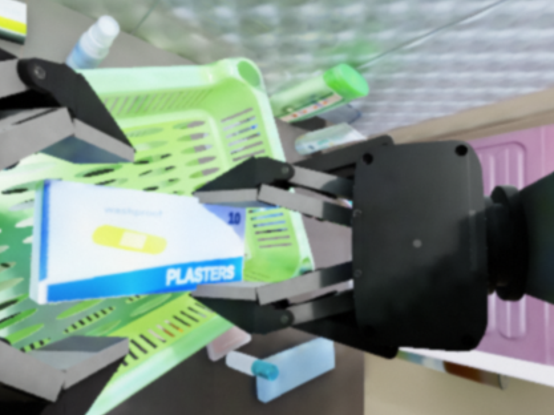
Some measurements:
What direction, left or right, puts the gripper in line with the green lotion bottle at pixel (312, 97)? right
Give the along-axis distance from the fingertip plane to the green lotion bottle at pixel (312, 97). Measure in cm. about 34.5 centimetres
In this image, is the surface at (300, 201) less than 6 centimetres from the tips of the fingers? no
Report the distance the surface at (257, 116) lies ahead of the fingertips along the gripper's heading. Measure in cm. about 12.9 centimetres
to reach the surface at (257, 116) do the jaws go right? yes
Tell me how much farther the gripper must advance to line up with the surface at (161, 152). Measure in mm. about 114 millimetres
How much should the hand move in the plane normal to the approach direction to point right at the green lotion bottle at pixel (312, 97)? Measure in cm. right: 8.4 centimetres / up: 21.5 centimetres
